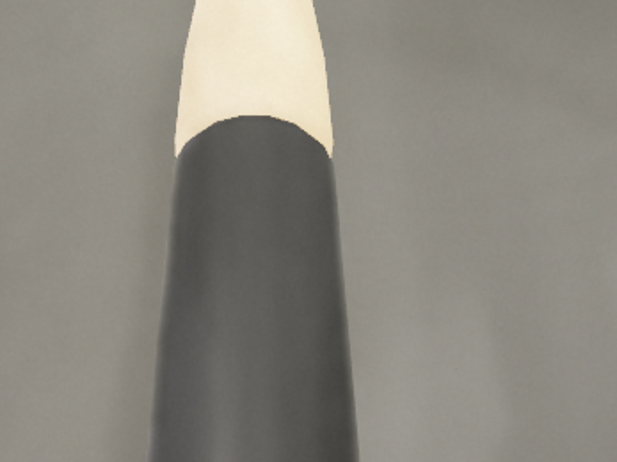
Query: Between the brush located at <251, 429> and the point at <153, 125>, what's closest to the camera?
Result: The brush located at <251, 429>, by the look of it.
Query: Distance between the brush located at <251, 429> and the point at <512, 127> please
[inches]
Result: About 5.6 inches, straight-line.
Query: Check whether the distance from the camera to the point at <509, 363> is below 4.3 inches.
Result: nope
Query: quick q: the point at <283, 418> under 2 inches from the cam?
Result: nope
